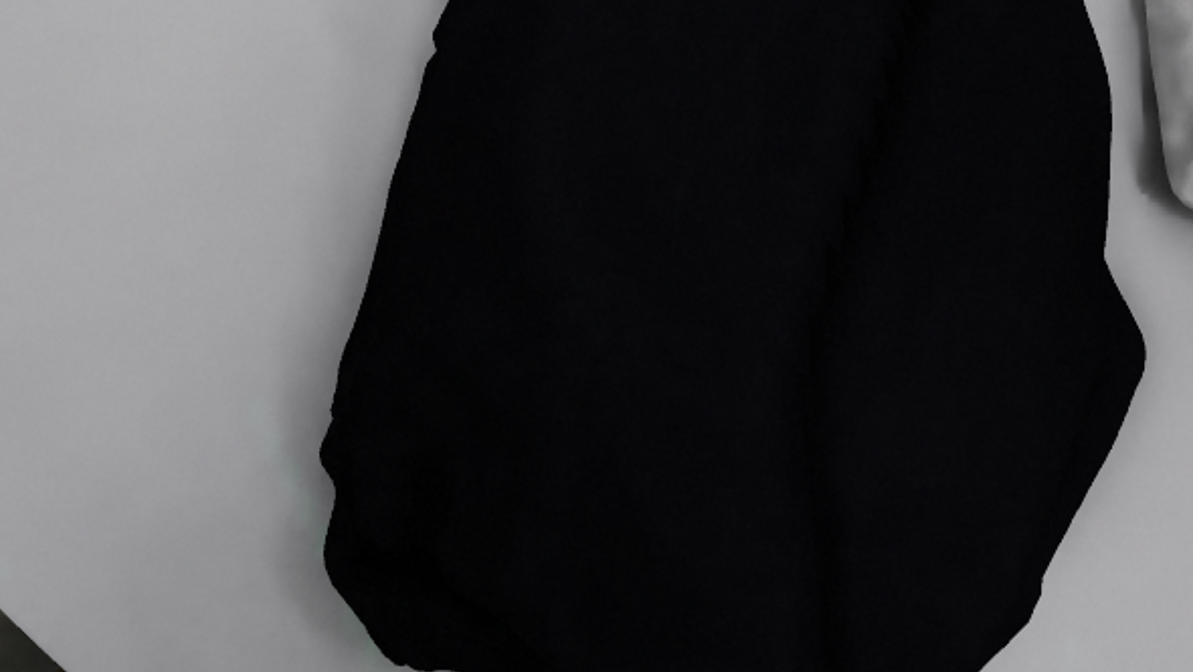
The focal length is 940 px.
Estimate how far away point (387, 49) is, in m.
0.314
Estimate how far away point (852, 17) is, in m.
0.242
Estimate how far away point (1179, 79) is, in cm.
29.6
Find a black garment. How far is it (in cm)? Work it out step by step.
Pixel: (771, 221)
Edges: (400, 154), (1110, 151)
Apparent size = √((1110 - 400)² + (154 - 151)²) = 710 px
Actual size ≈ 19.0 cm
Depth = focal length × actual size / apparent size = 940 × 19.0 / 710 = 25.2 cm
